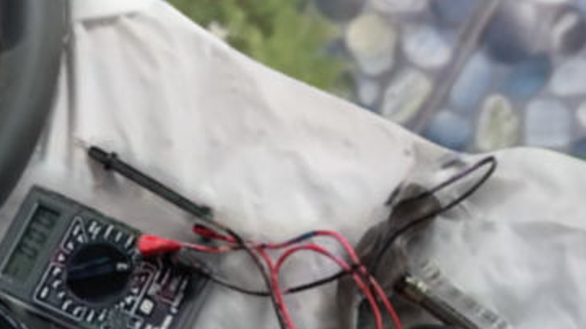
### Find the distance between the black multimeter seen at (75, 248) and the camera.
1.78 m.

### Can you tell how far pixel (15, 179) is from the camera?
1.82 m.

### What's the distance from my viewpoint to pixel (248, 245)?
1.77 m.

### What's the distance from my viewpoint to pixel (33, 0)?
1.83 m.

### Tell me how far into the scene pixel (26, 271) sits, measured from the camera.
1.78 m.

